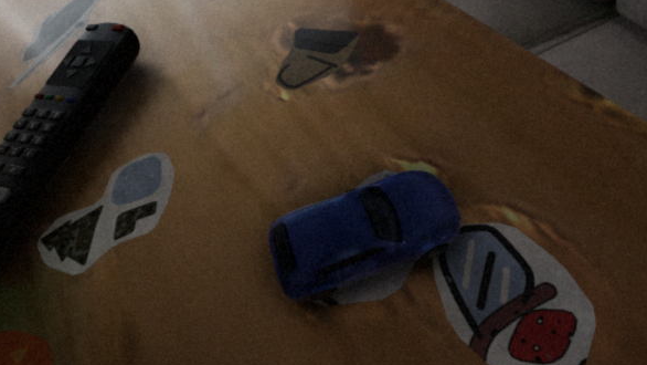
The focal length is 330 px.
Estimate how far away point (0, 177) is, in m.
0.161
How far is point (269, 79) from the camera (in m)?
0.178
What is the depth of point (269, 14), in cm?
20.3
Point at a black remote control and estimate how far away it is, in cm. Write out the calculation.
Pixel: (70, 110)
Opposite edges: (7, 132), (59, 169)
Size in pixels = √((59 − 7)² + (169 − 132)²) = 64 px
True size ≈ 3.4 cm
Distance = focal length × true size / size in pixels = 330 × 3.4 / 64 = 17.5 cm
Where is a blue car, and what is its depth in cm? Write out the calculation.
Pixel: (380, 235)
Opposite edges: (275, 267), (454, 200)
Size in pixels = √((454 − 275)² + (267 − 200)²) = 191 px
True size ≈ 6.6 cm
Distance = focal length × true size / size in pixels = 330 × 6.6 / 191 = 11.4 cm
